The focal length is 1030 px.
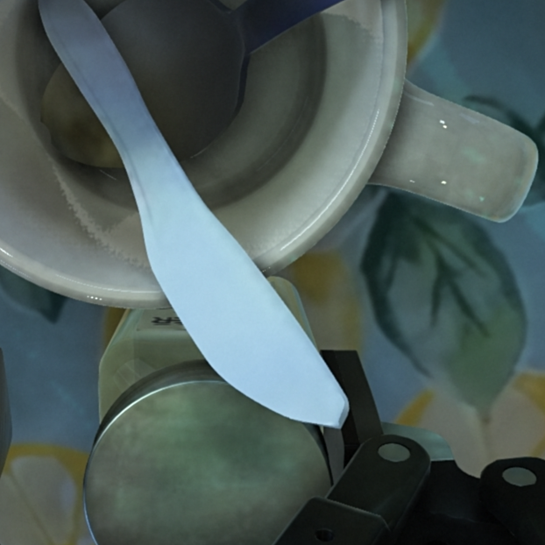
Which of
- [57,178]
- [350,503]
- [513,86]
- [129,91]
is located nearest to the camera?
[350,503]

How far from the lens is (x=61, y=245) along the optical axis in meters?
0.183

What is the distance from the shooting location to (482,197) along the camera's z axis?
0.182 meters

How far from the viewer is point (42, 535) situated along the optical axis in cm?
27.6

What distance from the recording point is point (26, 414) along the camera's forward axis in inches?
10.59

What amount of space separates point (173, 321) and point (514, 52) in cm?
11.5

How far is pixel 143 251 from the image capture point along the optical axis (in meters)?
0.199

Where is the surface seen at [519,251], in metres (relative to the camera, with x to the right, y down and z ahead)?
(0.063, -0.005, 0.269)

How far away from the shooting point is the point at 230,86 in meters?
0.218

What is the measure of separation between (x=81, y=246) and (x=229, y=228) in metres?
0.036

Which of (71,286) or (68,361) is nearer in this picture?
(71,286)

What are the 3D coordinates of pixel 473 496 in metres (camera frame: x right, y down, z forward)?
(0.032, 0.036, 0.165)

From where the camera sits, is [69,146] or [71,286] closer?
[71,286]

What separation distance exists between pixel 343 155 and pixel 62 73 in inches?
3.73

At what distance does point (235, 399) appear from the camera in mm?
168

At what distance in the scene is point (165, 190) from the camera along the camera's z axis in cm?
18.1

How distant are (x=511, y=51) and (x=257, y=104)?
0.064 meters
